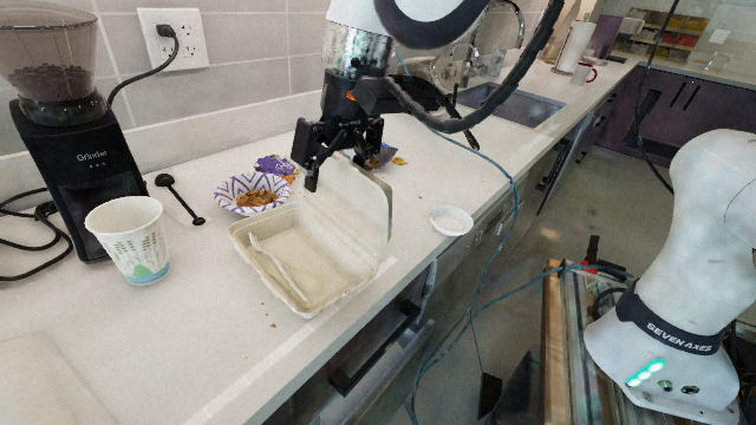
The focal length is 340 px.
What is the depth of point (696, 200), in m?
0.445
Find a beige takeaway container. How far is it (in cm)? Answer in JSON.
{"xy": [337, 239], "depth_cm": 59.0}
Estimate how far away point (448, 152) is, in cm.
101.6
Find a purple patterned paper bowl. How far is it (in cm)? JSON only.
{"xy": [230, 193], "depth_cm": 69.1}
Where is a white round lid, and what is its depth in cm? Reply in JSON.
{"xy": [461, 220], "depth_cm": 73.7}
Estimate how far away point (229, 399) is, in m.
0.394
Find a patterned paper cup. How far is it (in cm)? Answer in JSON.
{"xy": [139, 243], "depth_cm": 45.9}
